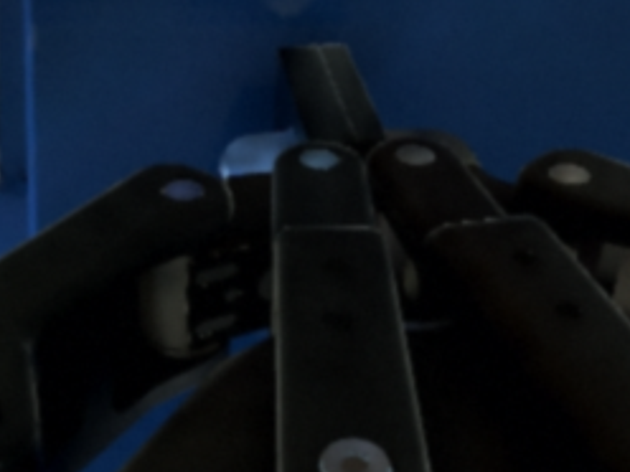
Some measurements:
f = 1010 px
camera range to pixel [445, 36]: 0.193 m
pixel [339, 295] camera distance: 0.099 m
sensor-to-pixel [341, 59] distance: 0.164 m
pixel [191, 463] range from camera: 0.089 m
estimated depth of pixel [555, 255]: 0.107 m
